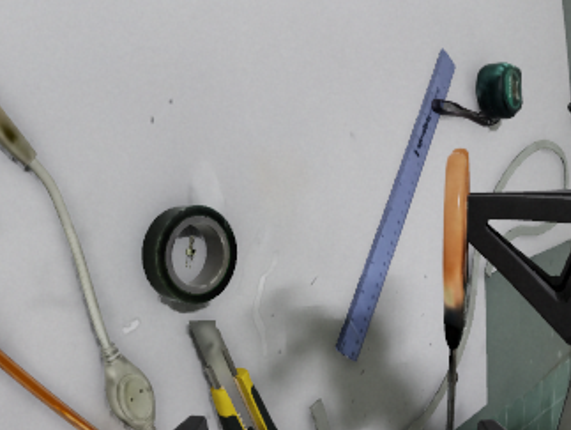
The camera sees the blue ruler seen at column 357, row 328 at a depth of 468 millimetres.
From the viewpoint of this photo, the white power cord seen at column 124, row 402 is 307 millimetres away.
When the spot at pixel column 167, row 377 and the orange pencil seen at column 2, row 363 are compared by camera distance, the farther is the spot at pixel column 167, row 377.
The blue ruler seen at column 357, row 328 and the spot at pixel column 552, row 280 sit about 230 millimetres from each other.
A straight line from the white power cord seen at column 124, row 402 to the long curved strip seen at column 322, row 418 would be 180 millimetres long.
